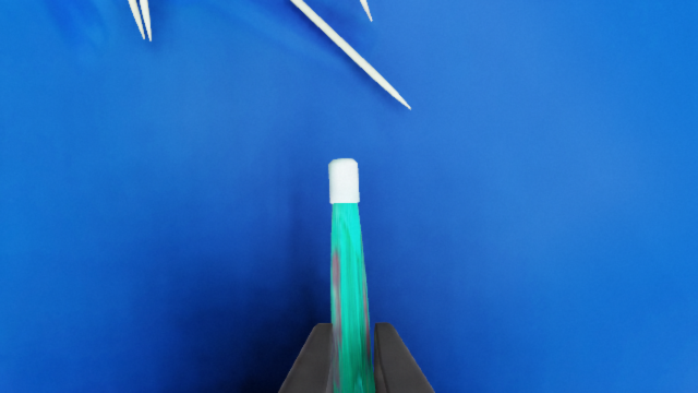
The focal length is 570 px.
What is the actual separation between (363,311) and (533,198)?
3.14 inches

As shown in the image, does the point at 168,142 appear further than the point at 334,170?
Yes

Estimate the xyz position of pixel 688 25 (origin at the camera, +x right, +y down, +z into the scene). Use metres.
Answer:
(0.095, -0.048, 0.159)

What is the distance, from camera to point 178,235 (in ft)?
0.533

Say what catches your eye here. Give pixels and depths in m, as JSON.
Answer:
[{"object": "long thin stick", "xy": [303, 7], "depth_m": 0.150}, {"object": "green paper umbrella pick", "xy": [345, 347], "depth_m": 0.104}]

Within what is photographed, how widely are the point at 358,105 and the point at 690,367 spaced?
126mm

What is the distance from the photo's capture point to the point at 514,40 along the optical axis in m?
0.159

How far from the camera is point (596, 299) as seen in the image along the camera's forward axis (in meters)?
0.167

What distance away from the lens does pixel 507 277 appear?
166 millimetres

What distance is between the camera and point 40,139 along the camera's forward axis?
0.521ft

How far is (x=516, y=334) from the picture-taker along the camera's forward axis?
6.59 inches

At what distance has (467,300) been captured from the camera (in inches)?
6.54

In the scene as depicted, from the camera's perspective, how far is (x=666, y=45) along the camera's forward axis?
0.160 metres

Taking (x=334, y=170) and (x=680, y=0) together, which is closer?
(x=334, y=170)

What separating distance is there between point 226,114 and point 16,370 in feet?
0.317

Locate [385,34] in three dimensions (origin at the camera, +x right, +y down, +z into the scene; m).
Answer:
(0.010, -0.045, 0.158)

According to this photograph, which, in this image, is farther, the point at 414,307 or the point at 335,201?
the point at 414,307
